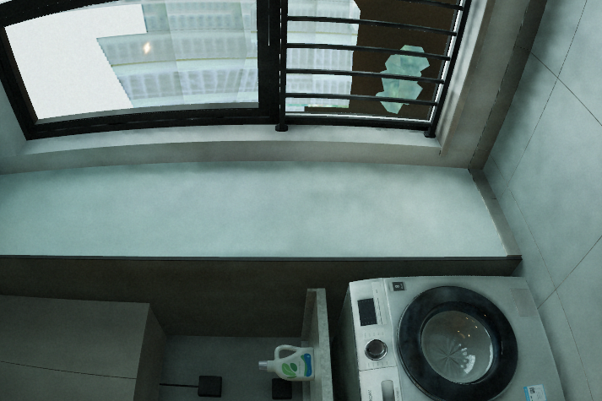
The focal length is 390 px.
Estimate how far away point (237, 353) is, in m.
2.03
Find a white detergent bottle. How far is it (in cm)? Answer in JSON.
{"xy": [300, 371], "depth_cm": 168.3}
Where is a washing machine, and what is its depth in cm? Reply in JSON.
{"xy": [462, 349], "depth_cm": 124.6}
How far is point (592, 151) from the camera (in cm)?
105.6
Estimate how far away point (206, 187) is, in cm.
178.4
